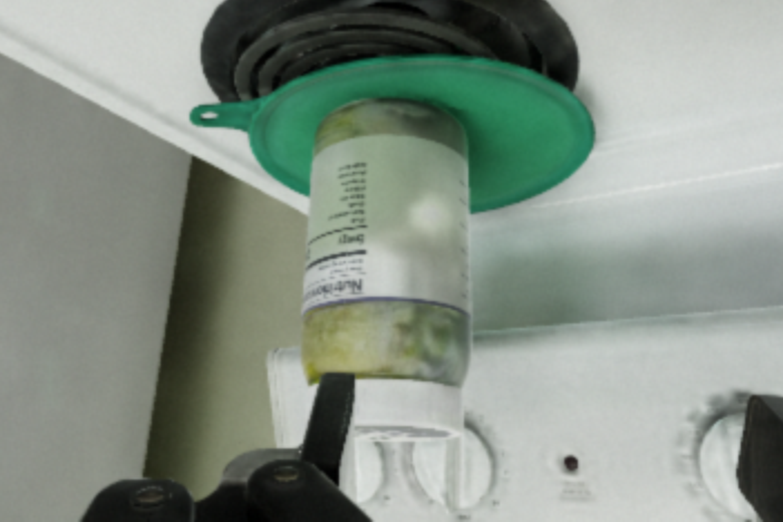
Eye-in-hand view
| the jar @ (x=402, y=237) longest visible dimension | 13.6 cm. |
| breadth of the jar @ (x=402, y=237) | 8.0 cm. |
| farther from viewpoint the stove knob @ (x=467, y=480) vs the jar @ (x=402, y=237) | The stove knob. |
